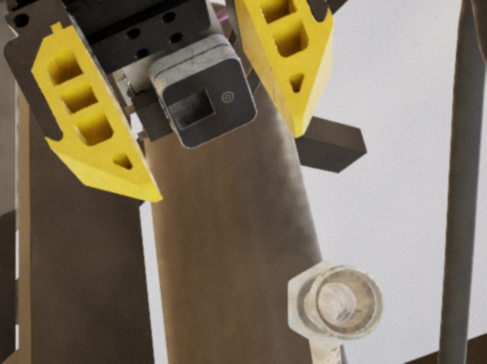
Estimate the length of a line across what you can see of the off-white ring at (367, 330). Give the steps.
Actual size ≈ 1.7 cm
Opposite edges: (346, 265), (346, 340)
Size in the image = 340 - 265 = 75 px
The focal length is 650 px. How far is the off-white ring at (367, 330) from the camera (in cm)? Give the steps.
Depth = focal length × actual size / size in the image = 650 × 1.7 / 75 = 14.7 cm
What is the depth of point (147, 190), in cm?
21.7
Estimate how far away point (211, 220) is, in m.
0.65
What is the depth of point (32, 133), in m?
1.23
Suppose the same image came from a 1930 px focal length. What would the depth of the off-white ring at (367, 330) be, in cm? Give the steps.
Depth = focal length × actual size / size in the image = 1930 × 1.7 / 75 = 43.7 cm
